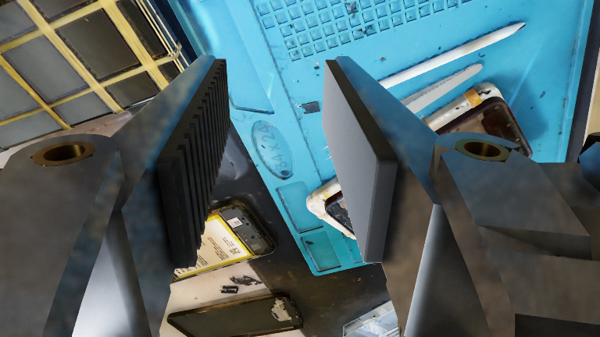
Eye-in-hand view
How far forward, along the gripper's axis, is the white banded phone at pixel column 484, row 93 from the tips of the jaws?
(A) 3 inches
(B) 5 inches
B

What advance is still needed to bring the fingertips level with the silver metal tweezers?
(A) 11 inches
(B) 5 inches
B

Along the approach axis only, how far from the fingertips to the black phone case at pixel column 280, row 311?
(A) 8 inches
(B) 2 inches
(C) 4 inches
A

Which ways, and how much each, should the gripper shift so its fingertips land on point column 308, row 161?
(A) left 1 inch, down 4 inches, forward 6 inches
(B) right 1 inch, up 4 inches, forward 6 inches
(C) right 1 inch, down 4 inches, forward 6 inches
(D) left 1 inch, up 4 inches, forward 6 inches
C

need to line the fingers up with the silver metal tweezers, which way, left or right?
(A) right
(B) left
A

Is the gripper going to be short of point column 112, row 66 even after moving 10 inches in the direction it points?
(A) No
(B) Yes
A

What distance along the pointing axis separates the jaws from point column 290, row 149?
(A) 25 inches
(B) 3 inches
(C) 12 inches
(D) 6 inches
D

